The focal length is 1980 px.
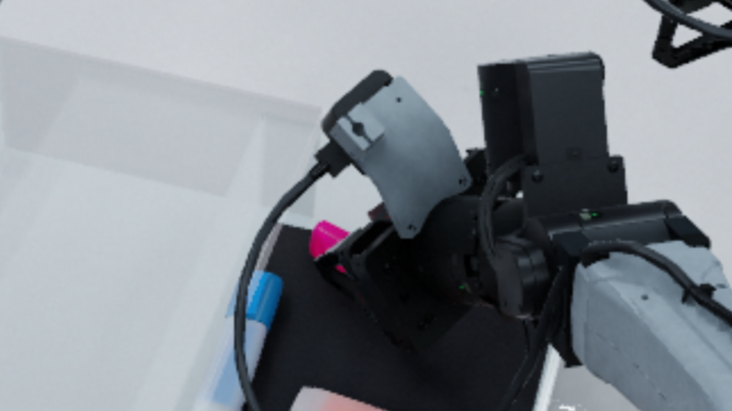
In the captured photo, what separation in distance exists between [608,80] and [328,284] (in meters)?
0.273

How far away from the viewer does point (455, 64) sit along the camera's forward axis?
1.305m

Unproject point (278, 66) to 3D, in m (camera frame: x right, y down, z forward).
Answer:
(-0.057, -0.090, 1.290)

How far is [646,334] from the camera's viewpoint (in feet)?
2.699

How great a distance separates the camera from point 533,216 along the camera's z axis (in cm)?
94.3

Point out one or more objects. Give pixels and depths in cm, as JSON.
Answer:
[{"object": "orange highlighter", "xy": [339, 409], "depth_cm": 105.7}]

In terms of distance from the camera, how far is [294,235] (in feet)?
3.831

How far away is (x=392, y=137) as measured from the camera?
1.033 meters

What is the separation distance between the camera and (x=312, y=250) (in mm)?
1147

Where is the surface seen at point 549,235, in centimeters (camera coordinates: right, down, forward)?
(8.2, 1.3, 89.4)

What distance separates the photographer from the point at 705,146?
1266 millimetres

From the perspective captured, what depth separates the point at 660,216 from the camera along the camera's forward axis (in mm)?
908
